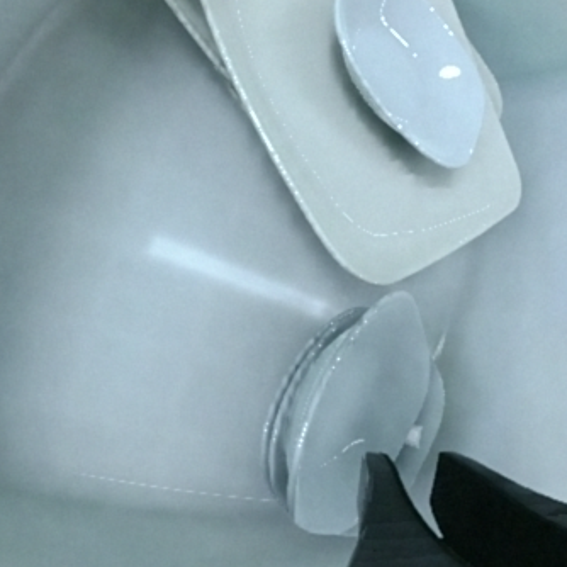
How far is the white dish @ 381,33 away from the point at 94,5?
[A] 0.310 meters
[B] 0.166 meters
B
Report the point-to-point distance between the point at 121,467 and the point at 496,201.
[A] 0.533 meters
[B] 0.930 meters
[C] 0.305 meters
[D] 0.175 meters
C
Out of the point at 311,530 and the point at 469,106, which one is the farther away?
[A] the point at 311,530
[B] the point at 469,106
B
